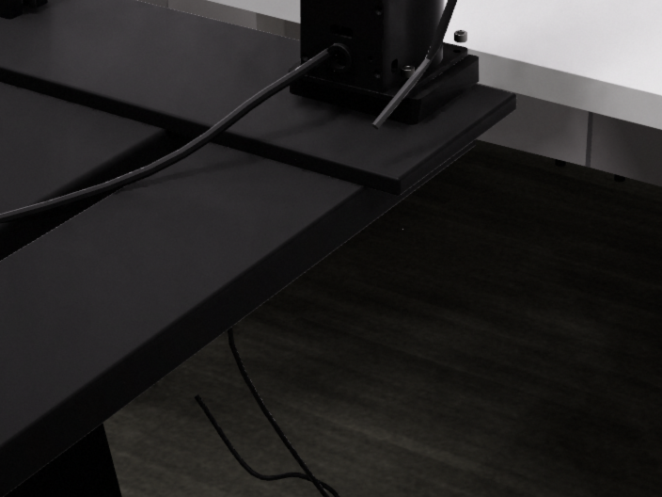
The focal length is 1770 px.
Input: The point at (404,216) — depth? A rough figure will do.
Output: 2.6 m
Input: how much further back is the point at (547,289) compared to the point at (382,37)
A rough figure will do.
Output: 1.4 m
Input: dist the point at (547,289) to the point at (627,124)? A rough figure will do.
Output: 0.4 m
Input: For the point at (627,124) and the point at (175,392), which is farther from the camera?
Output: The point at (627,124)
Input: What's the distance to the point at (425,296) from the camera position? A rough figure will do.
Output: 2.4 m
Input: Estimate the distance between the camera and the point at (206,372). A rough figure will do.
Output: 2.2 m
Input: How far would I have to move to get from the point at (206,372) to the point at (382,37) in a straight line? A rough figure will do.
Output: 1.2 m
